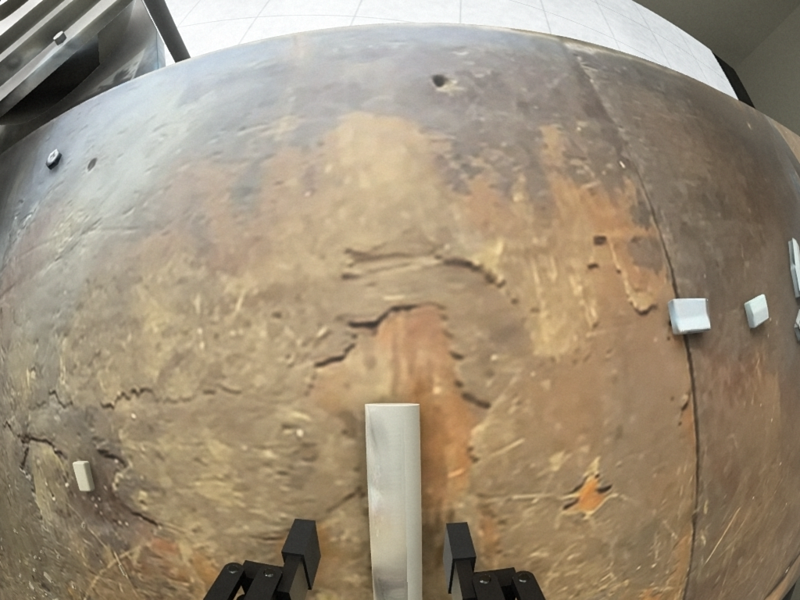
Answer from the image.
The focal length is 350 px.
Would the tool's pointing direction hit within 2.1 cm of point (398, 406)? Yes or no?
No.
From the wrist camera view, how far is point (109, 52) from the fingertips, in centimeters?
approx 40.8 cm
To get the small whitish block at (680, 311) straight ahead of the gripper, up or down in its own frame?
The gripper should go up.
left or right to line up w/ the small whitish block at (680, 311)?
Right!
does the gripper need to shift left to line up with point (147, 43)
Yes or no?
Yes.
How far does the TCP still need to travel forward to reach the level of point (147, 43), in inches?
About 4.6 in.
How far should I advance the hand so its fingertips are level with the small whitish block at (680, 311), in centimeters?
It's 4.5 cm.
